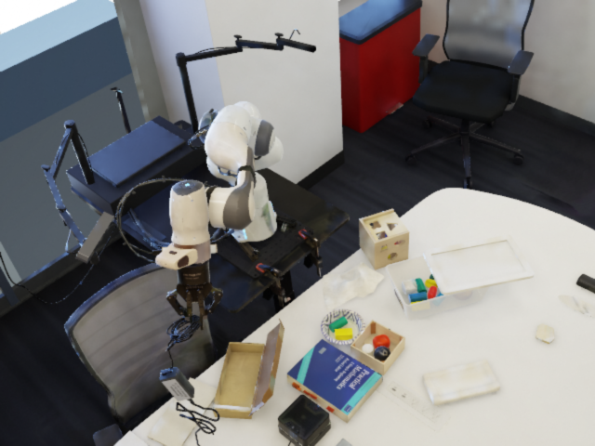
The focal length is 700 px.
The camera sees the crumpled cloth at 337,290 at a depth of 2.55 meters.
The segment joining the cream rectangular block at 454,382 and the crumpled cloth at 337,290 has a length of 0.55 meters.
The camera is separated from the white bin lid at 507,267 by 2.43 meters.
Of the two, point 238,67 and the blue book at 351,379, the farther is point 238,67.
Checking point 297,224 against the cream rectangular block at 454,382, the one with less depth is the cream rectangular block at 454,382.
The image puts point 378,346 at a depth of 2.32 meters.
